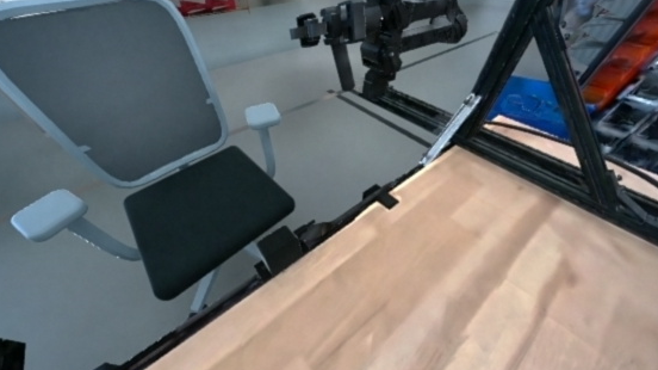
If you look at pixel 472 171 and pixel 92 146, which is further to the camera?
pixel 92 146

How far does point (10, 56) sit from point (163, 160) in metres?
0.435

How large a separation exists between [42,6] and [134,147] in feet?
1.300

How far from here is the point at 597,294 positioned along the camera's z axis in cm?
29.5

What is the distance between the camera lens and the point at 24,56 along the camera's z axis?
52.9 cm

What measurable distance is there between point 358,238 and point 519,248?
221 millimetres

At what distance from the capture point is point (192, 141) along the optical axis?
2.943 ft

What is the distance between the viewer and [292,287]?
0.952 feet

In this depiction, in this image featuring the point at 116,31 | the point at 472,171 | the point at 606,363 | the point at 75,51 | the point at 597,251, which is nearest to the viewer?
the point at 606,363

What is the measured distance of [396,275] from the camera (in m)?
0.304

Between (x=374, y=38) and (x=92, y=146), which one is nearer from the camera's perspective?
(x=374, y=38)

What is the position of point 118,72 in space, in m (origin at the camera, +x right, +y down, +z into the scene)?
(-0.655, -0.349, 0.662)

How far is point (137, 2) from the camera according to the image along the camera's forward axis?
63.6cm

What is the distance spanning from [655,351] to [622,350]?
0.031m

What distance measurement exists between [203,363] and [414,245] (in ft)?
0.948

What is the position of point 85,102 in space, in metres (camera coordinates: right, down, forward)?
(-0.728, -0.246, 0.632)

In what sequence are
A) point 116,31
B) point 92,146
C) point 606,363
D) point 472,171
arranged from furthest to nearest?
point 92,146 → point 116,31 → point 472,171 → point 606,363

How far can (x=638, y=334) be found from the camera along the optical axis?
0.268 meters

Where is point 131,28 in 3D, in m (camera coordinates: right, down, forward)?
(-0.603, -0.477, 0.648)

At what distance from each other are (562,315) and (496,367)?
108 millimetres

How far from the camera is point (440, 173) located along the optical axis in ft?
1.418

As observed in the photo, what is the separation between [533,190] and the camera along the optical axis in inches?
16.04
